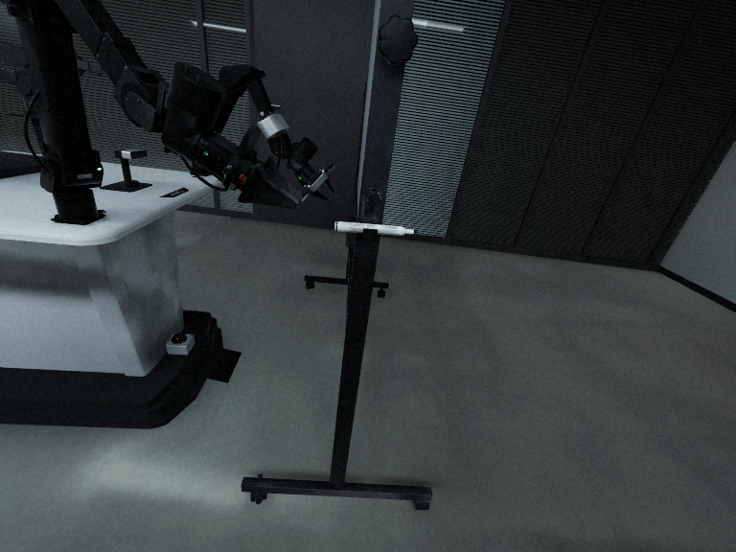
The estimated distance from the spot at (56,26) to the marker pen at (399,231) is 62 centimetres.
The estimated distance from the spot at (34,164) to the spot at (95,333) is 53 centimetres.
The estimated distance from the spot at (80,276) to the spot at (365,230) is 90 centimetres.
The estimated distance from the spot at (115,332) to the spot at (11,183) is 46 centimetres.
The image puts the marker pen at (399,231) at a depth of 50 centimetres.
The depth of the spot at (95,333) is 96 centimetres.
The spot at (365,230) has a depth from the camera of 49 centimetres.
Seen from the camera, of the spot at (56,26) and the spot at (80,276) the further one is the spot at (80,276).
